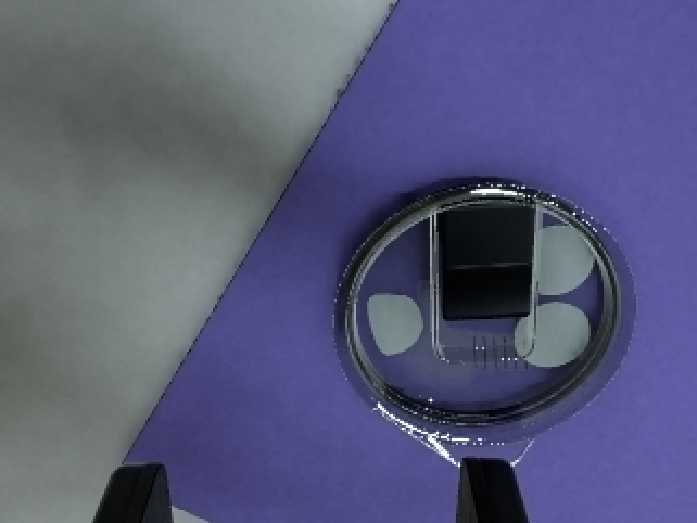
The clear mug lid at (511, 335) — depth? Answer: It's about 22.2cm away.
Judging by the image, how wide do you think the clear mug lid at (511, 335) is? Answer: Approximately 8.1cm.
